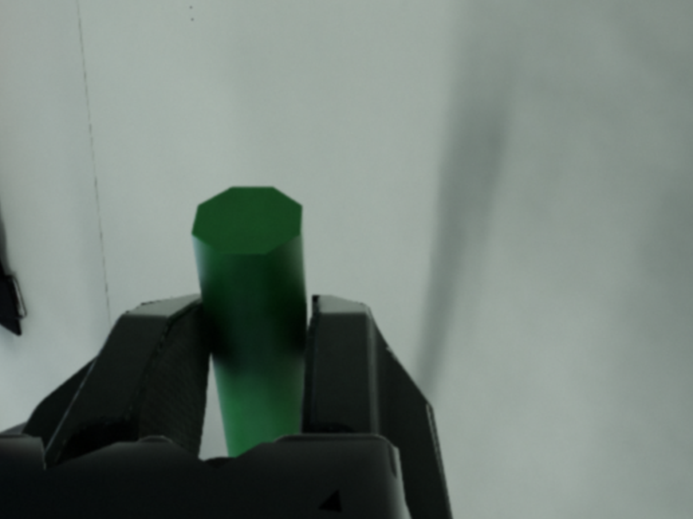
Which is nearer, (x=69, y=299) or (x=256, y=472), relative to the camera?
(x=256, y=472)

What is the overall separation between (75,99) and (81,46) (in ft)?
0.102

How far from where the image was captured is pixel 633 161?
0.143m

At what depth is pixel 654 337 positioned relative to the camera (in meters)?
0.151

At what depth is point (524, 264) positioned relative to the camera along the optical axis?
0.171 meters

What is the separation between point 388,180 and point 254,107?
61 millimetres

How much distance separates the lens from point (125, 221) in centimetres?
35.0

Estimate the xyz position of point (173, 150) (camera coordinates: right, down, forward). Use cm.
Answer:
(-6.5, -4.1, 29.0)

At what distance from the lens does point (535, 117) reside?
0.157m

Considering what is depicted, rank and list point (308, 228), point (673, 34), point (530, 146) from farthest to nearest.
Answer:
point (308, 228), point (530, 146), point (673, 34)

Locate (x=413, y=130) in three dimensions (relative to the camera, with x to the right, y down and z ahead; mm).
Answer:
(16, -31, 186)

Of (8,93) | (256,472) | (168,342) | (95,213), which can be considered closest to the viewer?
(256,472)

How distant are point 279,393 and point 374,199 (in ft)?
0.283

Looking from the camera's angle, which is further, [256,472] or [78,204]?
[78,204]

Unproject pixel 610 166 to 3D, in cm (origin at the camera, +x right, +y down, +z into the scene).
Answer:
(5.0, -1.7, 14.7)

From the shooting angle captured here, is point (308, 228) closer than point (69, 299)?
Yes

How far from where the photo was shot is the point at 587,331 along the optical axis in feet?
0.535

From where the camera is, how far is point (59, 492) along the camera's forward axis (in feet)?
0.162

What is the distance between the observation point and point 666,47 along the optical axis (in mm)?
132

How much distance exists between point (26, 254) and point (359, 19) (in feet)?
1.254

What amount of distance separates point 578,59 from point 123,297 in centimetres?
28.6

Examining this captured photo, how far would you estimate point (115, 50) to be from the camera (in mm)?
303
